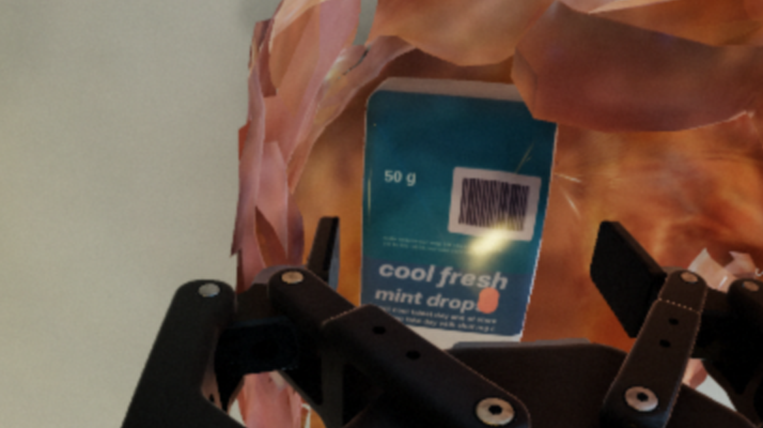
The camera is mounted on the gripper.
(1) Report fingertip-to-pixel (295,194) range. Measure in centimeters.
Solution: Pixel (295,194) lies roughly 6.7 cm from the fingertips.
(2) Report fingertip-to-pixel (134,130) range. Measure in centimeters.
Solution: Pixel (134,130) lies roughly 13.5 cm from the fingertips.
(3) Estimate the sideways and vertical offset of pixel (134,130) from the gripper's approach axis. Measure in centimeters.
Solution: You'd move 12.9 cm to the left and 2.7 cm up.
